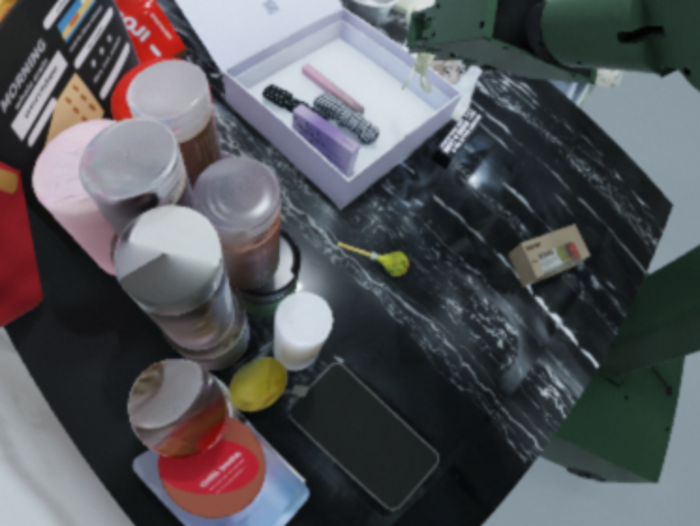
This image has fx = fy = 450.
**Question:** Of the surface at (173,190) and the red label jar at (244,464), which sits deeper in the scene?
**Answer:** the red label jar at (244,464)

**Question:** Of the surface at (301,17) and the surface at (374,453), which sits deeper in the scene?
**Answer:** the surface at (301,17)

**Question:** Of the surface at (376,466) and the surface at (246,260), which sits deeper in the scene?
**Answer:** the surface at (376,466)

**Question:** Of the surface at (612,408) and the surface at (197,419), which sits deeper in the scene?
**Answer:** the surface at (612,408)

**Question:** Work out how far the red label jar at (244,464) is from the surface at (197,419).
**Answer:** 6.7 centimetres

**Question:** How long would a straight line from the surface at (173,190) to the surface at (376,466) be?
**Answer:** 33.4 centimetres

**Question:** Now find how far the surface at (246,260) is from the surface at (374,453).
**Answer:** 24.4 centimetres

